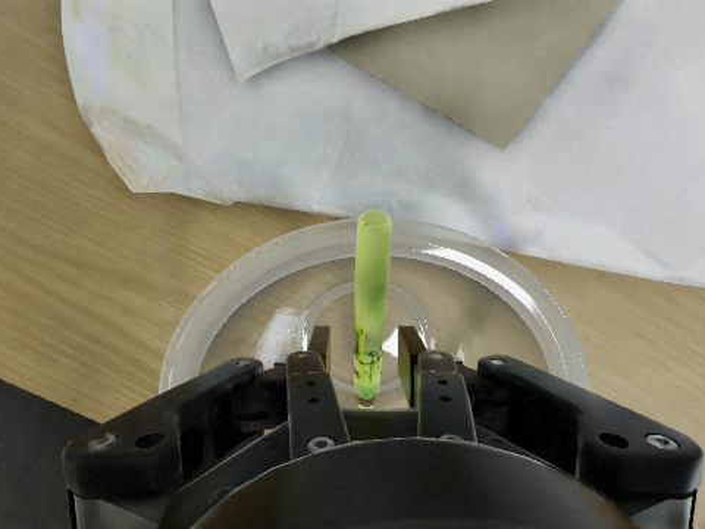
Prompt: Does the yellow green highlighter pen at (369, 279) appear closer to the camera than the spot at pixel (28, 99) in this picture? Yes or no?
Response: yes

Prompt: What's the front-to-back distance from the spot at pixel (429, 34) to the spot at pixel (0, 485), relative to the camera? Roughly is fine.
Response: 105 cm

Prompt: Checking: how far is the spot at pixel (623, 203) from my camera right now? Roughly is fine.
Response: 18 cm

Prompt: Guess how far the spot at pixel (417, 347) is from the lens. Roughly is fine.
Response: 15 cm

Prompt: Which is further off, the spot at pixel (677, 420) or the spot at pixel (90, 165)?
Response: the spot at pixel (677, 420)

